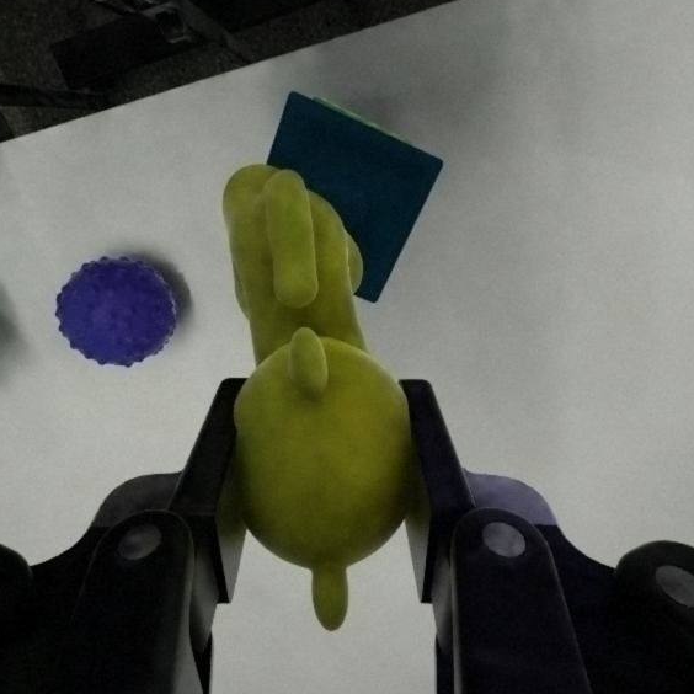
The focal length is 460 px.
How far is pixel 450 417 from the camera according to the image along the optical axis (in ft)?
1.49

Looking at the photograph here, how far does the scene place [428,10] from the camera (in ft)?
1.00

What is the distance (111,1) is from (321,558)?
3.513ft

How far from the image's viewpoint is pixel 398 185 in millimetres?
153

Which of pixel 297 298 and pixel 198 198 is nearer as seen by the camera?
pixel 297 298

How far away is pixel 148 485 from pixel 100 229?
36.0 centimetres

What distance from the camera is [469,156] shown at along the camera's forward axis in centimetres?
34.6

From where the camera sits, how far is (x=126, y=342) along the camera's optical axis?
324 millimetres

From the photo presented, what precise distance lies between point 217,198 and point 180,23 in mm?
117

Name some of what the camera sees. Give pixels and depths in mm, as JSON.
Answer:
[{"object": "yellow toy", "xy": [327, 511], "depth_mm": 72}, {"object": "purple ball", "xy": [137, 295], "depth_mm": 322}]

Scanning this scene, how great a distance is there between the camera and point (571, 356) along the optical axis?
42.4 centimetres

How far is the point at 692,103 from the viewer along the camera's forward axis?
334 millimetres

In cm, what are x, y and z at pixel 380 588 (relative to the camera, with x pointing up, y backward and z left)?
(-29.6, -56.5, -4.1)

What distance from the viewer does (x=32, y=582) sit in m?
0.05

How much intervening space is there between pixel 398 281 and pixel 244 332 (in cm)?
14.4

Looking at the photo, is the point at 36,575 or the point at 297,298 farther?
the point at 297,298

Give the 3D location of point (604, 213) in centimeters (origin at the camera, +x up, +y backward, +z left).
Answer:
(10.6, -36.7, -20.4)

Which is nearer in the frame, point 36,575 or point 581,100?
point 36,575
